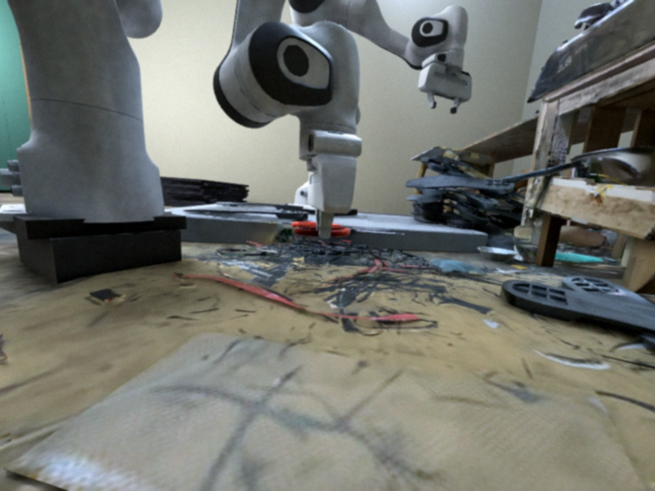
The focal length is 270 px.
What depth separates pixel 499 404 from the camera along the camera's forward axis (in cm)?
15.2

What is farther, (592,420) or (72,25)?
(72,25)

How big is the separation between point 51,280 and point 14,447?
28.5 centimetres

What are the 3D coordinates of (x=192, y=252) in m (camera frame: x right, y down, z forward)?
(-0.248, 0.015, 0.521)

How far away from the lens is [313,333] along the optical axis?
0.765ft

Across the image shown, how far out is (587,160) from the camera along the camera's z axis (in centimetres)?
49.3

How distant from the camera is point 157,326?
0.24 meters

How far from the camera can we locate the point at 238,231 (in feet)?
2.02

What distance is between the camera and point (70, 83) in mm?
334

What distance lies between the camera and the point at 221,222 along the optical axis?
608 millimetres

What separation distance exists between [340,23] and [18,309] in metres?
1.07

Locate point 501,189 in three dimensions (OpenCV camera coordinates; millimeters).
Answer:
(482, -152, 691)

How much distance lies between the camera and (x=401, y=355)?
199 mm

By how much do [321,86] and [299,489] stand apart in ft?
1.23

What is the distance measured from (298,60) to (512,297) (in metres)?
0.38

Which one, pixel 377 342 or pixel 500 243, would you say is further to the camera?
pixel 500 243

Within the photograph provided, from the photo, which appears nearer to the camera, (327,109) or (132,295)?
(132,295)
